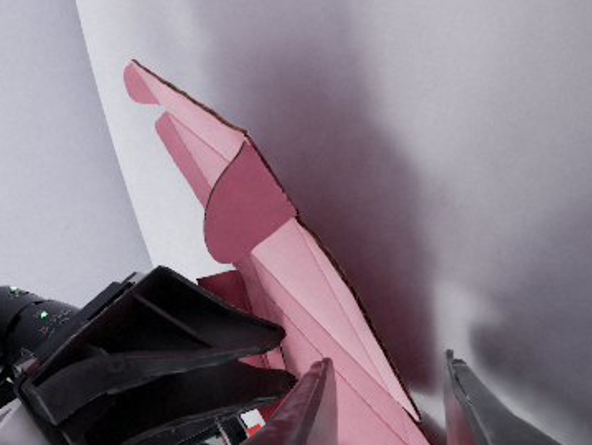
Query: How far is pixel x=393, y=434 from where the picture was taken, in cm? Roughly is fine.
Result: About 20 cm.
Query: depth of pixel x=394, y=378
Answer in cm. Roughly is fine.
Result: About 15 cm.
Query: how much behind pixel x=335, y=437 is pixel x=98, y=386
Answer in cm. Roughly is fine.
Result: About 14 cm.
Query: Pick the farther one: pixel x=582, y=281 or pixel x=131, y=254.
Result: Pixel x=131, y=254.
Query: What depth does the camera see pixel x=325, y=406 at, in cm? Roughly is fine.
Result: About 12 cm.
Query: Q: distance between pixel x=98, y=386 and pixel x=393, y=434, in cm? Roughly is fine.
Result: About 14 cm.
Query: Estimate the real-world distance between pixel x=131, y=254 and pixel x=394, y=378. Answer in cm. Roughly is fine.
Result: About 87 cm.
